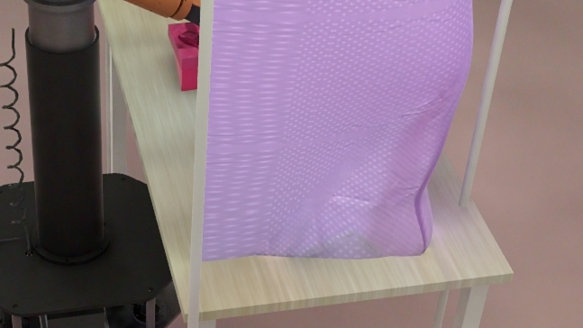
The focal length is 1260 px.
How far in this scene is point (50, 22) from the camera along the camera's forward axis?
256.7 centimetres

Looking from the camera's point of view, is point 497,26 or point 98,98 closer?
point 497,26

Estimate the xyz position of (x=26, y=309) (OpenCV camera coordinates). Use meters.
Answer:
(-0.597, 0.328, 2.829)

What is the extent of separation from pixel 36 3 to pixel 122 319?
0.861 m

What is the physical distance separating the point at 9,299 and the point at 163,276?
0.358 metres

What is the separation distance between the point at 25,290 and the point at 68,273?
0.365ft

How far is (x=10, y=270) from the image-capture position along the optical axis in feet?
9.588

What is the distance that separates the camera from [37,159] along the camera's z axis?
2809mm

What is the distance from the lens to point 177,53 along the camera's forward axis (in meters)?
2.920

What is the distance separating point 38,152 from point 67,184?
0.316 ft

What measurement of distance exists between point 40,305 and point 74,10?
0.711 metres

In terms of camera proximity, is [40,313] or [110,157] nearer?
[40,313]

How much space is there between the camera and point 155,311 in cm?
303.1

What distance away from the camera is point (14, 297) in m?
2.855

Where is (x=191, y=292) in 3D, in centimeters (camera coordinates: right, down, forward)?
(-18.2, 23.4, 229.6)

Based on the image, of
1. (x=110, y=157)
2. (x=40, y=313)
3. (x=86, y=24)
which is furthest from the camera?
(x=110, y=157)

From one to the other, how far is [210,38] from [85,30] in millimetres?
719

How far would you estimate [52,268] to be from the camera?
294.1 centimetres

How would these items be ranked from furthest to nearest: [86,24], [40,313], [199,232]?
[40,313] → [86,24] → [199,232]

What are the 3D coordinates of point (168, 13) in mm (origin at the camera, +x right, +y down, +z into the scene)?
(-219, -268, 2256)

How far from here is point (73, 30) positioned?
2587mm

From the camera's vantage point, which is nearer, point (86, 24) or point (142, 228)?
point (86, 24)

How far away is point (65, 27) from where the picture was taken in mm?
2575
